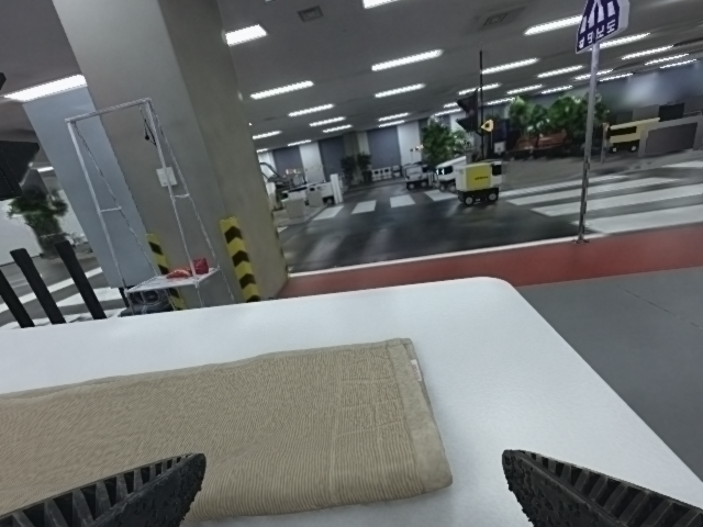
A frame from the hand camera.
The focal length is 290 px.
Quick check: how far is the spot at pixel 578,314 from the spot at pixel 151,508? (in cm) About 202.3 cm.
I need to know which of the rack at pixel 194,281 and the spot at pixel 190,376 is farther from the camera. The rack at pixel 194,281.
Determine whether the spot at pixel 361,488 is positioned farther from the camera than the spot at pixel 578,314. No.
